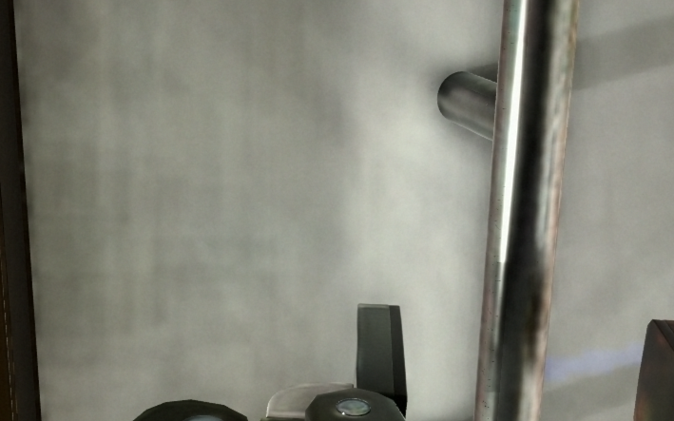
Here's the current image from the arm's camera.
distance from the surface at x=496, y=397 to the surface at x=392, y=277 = 3.6 cm
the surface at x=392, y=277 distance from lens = 19.6 cm
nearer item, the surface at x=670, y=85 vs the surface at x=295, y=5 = The surface at x=295, y=5
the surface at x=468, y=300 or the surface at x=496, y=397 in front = The surface at x=496, y=397
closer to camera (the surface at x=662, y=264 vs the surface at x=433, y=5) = The surface at x=433, y=5
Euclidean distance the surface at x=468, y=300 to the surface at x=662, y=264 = 4.8 cm
